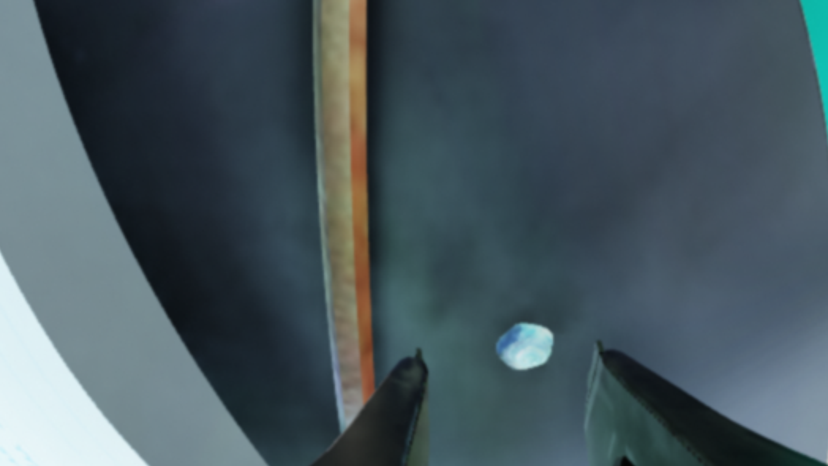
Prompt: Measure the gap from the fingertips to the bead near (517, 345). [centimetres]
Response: about 0.8 centimetres

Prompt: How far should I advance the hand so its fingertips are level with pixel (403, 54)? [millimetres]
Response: about 13 millimetres

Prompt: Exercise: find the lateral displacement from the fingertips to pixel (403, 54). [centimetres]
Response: 1.7 centimetres to the left

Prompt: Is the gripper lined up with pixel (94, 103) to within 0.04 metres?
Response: no

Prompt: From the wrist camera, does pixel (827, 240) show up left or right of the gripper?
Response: right

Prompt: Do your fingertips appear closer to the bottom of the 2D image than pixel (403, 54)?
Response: yes

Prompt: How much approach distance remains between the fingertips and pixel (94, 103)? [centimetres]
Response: about 1.5 centimetres

